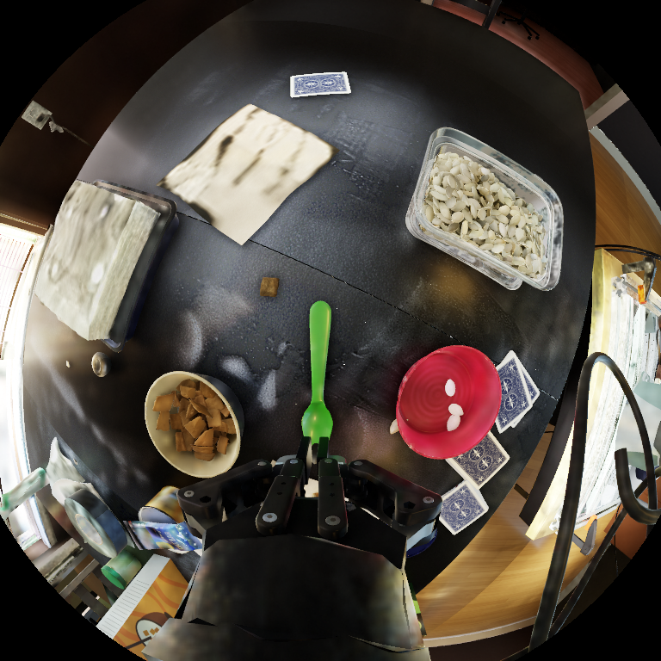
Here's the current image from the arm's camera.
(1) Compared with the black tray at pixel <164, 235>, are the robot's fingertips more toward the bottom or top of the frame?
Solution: bottom
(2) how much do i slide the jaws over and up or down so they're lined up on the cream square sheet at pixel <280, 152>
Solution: 52 mm left, then 312 mm up
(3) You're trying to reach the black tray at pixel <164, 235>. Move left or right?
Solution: left
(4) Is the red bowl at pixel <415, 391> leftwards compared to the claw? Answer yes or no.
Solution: no
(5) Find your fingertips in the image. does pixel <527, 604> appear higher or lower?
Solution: lower
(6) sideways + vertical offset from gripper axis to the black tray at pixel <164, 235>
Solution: 181 mm left, then 200 mm up
